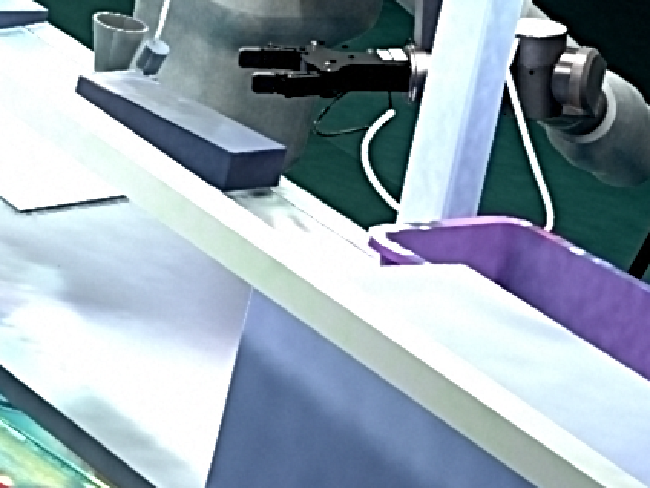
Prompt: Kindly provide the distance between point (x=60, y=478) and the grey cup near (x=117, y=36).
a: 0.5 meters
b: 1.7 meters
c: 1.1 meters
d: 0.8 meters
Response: a

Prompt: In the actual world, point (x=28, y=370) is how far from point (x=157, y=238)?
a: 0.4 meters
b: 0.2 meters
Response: a

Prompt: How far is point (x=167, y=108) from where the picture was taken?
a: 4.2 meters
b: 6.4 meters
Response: a

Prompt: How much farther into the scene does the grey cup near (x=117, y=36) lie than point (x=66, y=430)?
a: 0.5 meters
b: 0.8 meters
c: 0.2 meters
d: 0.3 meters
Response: b

